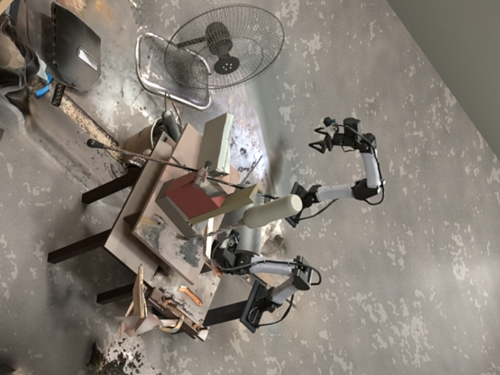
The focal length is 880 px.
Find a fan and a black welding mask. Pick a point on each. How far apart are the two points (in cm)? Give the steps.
Fan: at (222, 40), depth ≈ 438.1 cm
Black welding mask: at (66, 57), depth ≈ 397.2 cm
Offset in the image plane ≈ 70.9 cm
Depth offset = 438.1 - 397.2 = 40.9 cm
Straight-line distance = √(offset in the image plane² + depth offset²) = √(70.9² + 40.9²) = 81.9 cm
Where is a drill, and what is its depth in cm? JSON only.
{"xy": [196, 194], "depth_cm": 323.2}
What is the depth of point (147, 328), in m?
3.328
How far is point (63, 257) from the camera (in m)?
3.730
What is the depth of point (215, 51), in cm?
443.2
